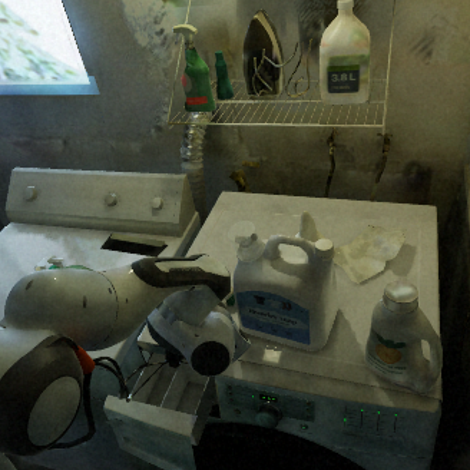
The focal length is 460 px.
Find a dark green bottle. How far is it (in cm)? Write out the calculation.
Position in the image: (225, 93)
Edges: (222, 53), (225, 100)
Apparent size = √((225 - 222)² + (100 - 53)²) = 47 px
True size ≈ 14.5 cm
Distance from the camera = focal length · true size / apparent size = 460 · 14.5 / 47 = 141.9 cm
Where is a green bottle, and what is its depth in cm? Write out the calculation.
Position in the image: (199, 83)
Edges: (187, 24), (201, 111)
Apparent size = √((201 - 187)² + (111 - 24)²) = 88 px
True size ≈ 25.8 cm
Distance from the camera = focal length · true size / apparent size = 460 · 25.8 / 88 = 134.9 cm
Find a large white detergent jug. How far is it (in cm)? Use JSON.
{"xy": [280, 284], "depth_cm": 93.6}
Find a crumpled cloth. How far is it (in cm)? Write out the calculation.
Position in the image: (374, 248)
Edges: (344, 268), (405, 228)
Apparent size = √((405 - 344)² + (268 - 228)²) = 73 px
True size ≈ 20.2 cm
Distance from the camera = focal length · true size / apparent size = 460 · 20.2 / 73 = 127.3 cm
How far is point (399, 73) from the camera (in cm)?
145.3
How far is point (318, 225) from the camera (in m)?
1.36
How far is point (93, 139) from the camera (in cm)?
201.1
